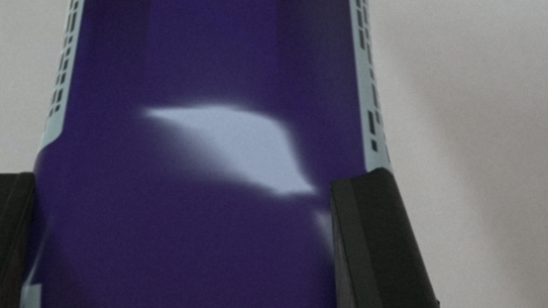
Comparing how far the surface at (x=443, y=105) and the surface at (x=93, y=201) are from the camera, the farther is the surface at (x=443, y=105).
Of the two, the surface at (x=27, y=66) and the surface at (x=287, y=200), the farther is the surface at (x=27, y=66).
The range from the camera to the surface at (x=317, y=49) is 11cm.
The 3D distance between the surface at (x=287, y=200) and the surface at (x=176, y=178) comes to 1cm.
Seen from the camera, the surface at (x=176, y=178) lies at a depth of 10cm.
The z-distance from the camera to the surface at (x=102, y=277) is 9cm.
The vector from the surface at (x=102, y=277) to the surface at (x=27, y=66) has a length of 14cm.
